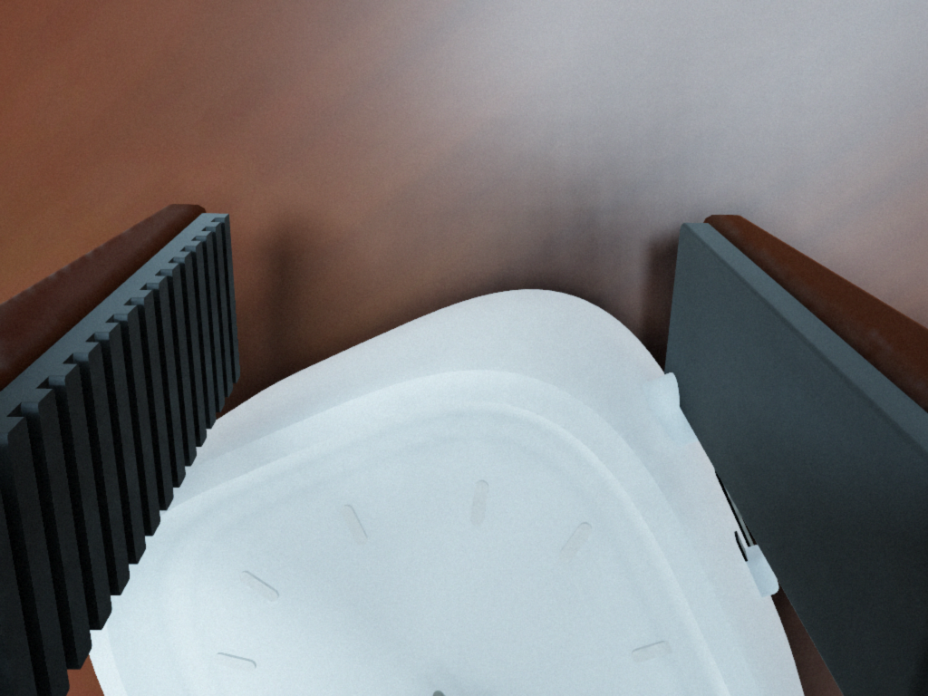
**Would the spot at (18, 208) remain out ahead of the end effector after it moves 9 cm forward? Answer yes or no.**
No.

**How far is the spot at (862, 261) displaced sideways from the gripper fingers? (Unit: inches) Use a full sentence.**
For the fingers to line up with the spot at (862, 261), the hand should shift 2.2 in to the right.

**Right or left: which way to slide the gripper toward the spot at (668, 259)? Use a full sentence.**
To line up with the spot at (668, 259), the gripper must shift right.

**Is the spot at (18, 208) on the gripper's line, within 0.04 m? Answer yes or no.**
No.

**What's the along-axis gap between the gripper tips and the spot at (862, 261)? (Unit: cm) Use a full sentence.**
The forward distance from the fingertips along the gripper's axis to the spot at (862, 261) is 1.2 cm.

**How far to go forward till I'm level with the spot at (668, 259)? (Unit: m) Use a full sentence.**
The forward distance from the fingertips along the gripper's axis to the spot at (668, 259) is 0.018 m.

